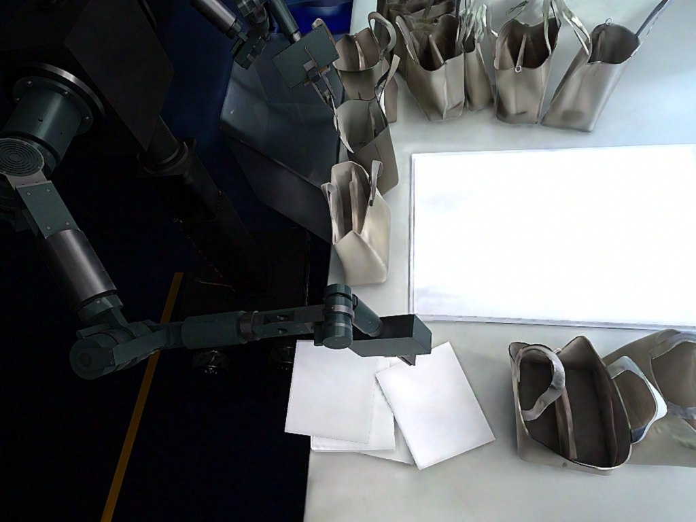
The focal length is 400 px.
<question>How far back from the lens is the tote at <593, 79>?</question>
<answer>Measured from the camera, the tote at <593, 79> is 1215 mm away.</answer>
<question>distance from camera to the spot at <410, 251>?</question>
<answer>The camera sees the spot at <410, 251> at a depth of 1218 mm.</answer>
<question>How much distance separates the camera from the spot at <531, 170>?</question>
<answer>In this image, the depth of the spot at <531, 170> is roughly 1303 mm.</answer>
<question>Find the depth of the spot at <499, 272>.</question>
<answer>The z-distance from the camera to the spot at <499, 272> is 1135 mm.</answer>
